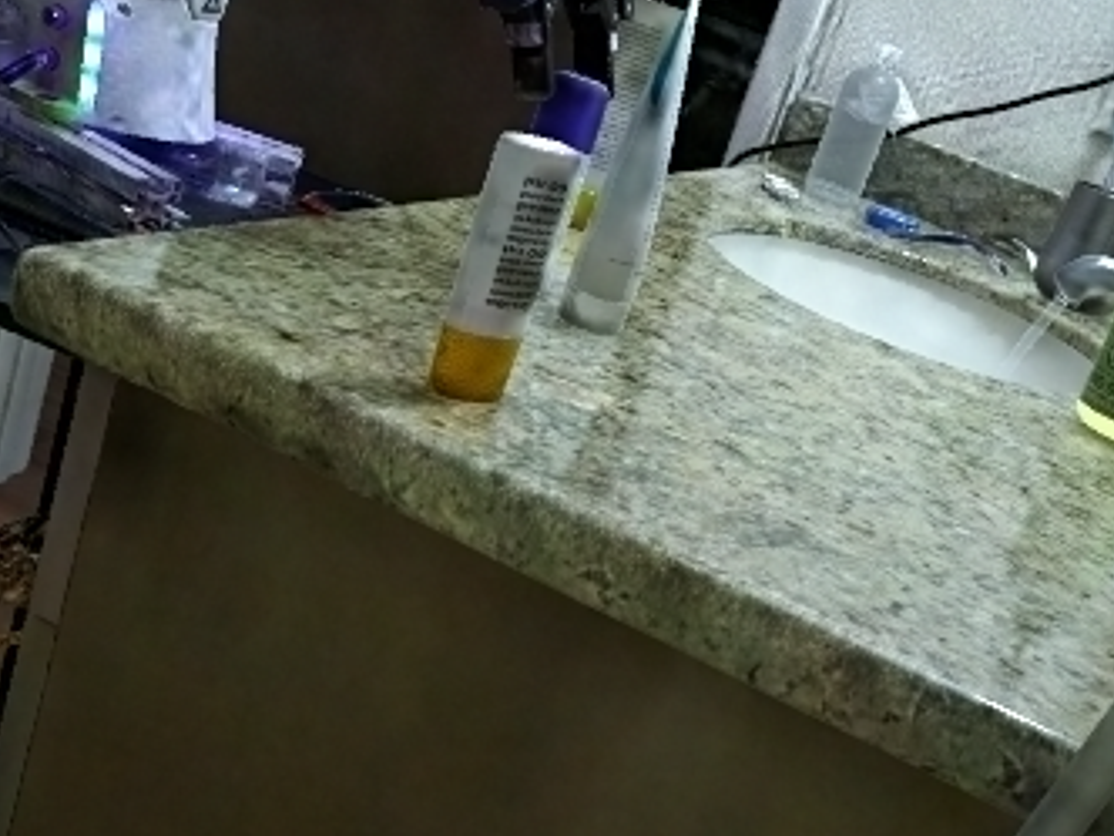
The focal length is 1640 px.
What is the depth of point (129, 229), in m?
1.114
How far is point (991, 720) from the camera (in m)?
0.594
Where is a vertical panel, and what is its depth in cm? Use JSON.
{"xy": [95, 407], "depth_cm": 74.2}
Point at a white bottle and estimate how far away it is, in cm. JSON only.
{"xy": [545, 169], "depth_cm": 67.9}
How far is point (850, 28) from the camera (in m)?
1.747
